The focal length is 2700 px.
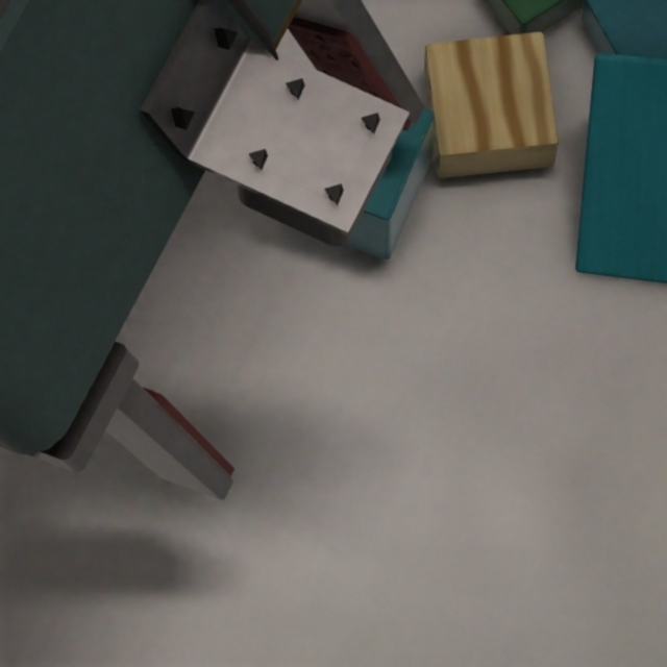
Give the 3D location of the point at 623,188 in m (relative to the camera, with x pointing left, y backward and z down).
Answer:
(-0.069, -0.645, -0.035)

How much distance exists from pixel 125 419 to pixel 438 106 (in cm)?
14.1

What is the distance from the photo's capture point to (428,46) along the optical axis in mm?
659

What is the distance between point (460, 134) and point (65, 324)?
0.177 m

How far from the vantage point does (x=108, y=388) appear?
1.719 feet

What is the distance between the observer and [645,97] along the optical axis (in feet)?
2.082

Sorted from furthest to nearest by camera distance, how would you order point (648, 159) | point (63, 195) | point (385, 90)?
point (648, 159)
point (385, 90)
point (63, 195)

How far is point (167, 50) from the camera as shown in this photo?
0.504 meters

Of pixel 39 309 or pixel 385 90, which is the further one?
pixel 385 90

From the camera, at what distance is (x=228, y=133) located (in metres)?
0.515

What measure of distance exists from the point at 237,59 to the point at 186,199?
0.029 meters

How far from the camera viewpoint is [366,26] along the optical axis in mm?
587

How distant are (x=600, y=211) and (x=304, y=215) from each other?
0.502ft

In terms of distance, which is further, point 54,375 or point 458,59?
point 458,59

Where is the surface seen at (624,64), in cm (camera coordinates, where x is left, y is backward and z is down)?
(-6.8, -63.1, -6.3)

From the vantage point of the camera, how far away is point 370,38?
58.9cm

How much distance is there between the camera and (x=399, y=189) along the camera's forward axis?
633mm
